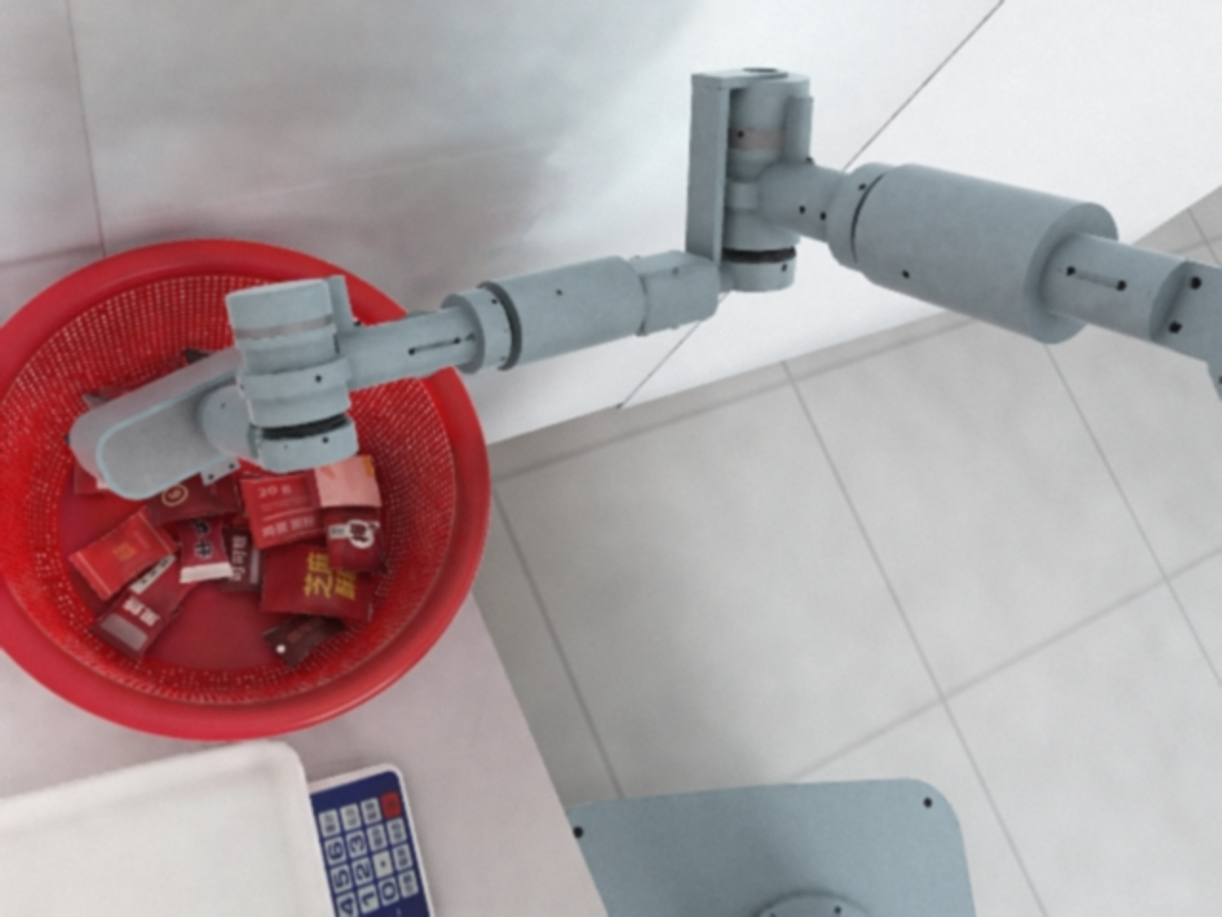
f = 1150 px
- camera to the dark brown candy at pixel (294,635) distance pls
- The dark brown candy at pixel (294,635) sits about 84.5 cm away.
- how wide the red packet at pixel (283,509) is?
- My estimate is 4.8 cm.
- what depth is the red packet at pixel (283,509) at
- Close to 86.5 cm.
